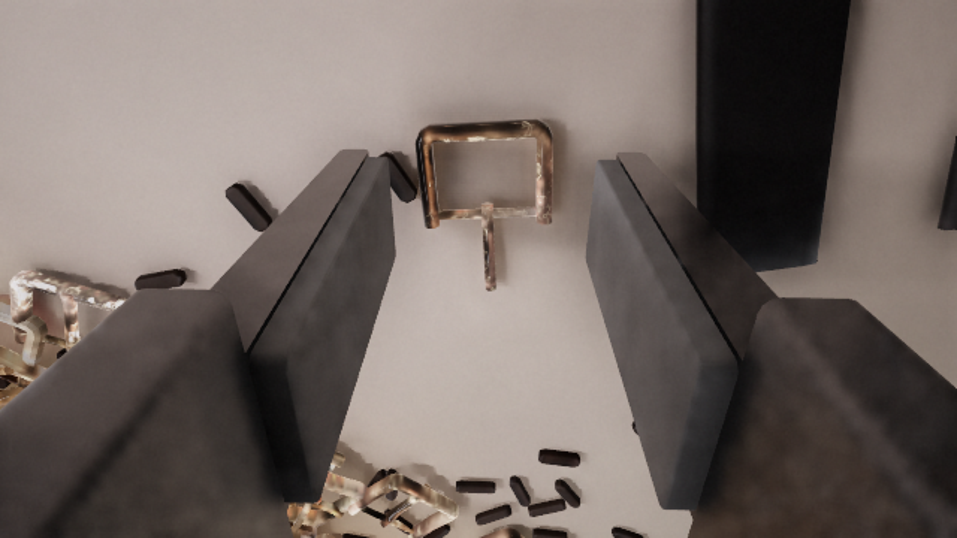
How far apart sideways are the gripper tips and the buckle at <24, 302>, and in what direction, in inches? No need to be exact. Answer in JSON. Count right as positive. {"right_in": -4}
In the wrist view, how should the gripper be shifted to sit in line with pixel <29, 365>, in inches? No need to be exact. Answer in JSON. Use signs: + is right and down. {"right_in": -4, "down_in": 2}
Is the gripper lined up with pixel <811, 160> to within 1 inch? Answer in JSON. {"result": false}
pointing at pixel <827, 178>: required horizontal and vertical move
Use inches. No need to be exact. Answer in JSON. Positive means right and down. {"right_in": 2, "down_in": 0}
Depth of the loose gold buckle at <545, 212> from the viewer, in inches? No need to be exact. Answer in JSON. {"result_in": 4}
